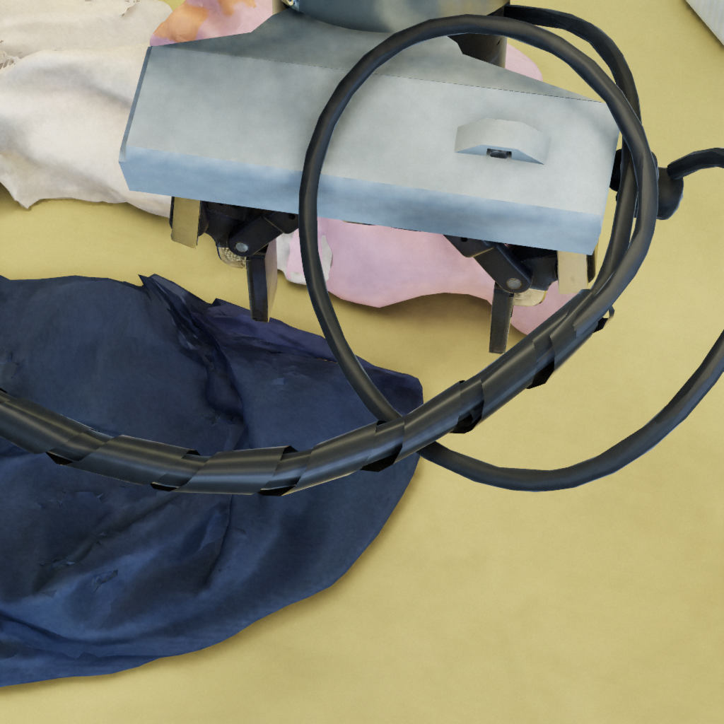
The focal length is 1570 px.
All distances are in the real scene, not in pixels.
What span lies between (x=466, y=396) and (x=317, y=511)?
0.323 meters

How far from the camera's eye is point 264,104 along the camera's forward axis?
43.1cm

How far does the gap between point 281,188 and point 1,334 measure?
0.372 m

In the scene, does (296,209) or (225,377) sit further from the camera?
(225,377)

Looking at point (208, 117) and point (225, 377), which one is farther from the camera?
point (225, 377)

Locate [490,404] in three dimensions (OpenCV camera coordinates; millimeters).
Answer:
(31, 10, 379)

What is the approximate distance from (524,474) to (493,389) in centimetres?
2.4

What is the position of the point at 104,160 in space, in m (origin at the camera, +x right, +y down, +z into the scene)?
(-0.135, -0.105, 0.821)

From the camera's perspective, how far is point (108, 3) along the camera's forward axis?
900 mm

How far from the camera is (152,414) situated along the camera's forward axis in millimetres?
738

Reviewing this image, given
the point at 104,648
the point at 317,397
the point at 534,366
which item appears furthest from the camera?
the point at 317,397

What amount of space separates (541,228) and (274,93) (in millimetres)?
82

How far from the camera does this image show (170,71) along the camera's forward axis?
436 millimetres

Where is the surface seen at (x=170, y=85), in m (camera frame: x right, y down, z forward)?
(-0.053, -0.077, 0.435)

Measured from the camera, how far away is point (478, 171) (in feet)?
1.383

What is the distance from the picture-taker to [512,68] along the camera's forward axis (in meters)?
0.844

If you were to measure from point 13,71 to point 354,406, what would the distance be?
0.266 metres

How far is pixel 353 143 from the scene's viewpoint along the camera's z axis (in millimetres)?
426

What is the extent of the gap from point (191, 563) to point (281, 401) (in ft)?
0.301

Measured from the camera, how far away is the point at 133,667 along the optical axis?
25.84 inches

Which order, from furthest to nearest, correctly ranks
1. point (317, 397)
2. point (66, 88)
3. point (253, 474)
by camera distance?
point (66, 88) > point (317, 397) > point (253, 474)

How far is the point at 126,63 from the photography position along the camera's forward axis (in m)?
0.819

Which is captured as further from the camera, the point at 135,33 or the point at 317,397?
the point at 135,33
